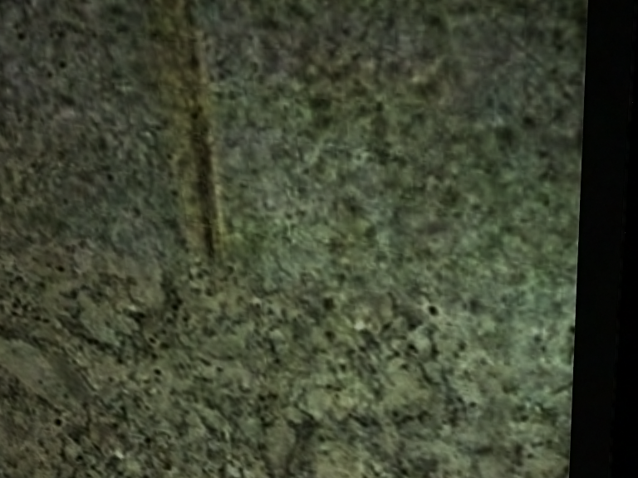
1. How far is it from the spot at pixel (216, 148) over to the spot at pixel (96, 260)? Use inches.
Roughly 4.3 inches
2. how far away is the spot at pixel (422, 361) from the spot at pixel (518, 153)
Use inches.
Roughly 5.1 inches
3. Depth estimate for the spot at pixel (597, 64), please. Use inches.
Roughly 21.9 inches
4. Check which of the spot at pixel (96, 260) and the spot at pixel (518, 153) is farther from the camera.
The spot at pixel (96, 260)
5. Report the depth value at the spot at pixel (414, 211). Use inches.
Roughly 25.2 inches
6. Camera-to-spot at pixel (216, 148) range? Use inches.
Roughly 26.2 inches
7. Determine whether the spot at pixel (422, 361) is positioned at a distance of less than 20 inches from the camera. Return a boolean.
False
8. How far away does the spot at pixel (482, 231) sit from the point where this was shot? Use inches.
Roughly 24.8 inches
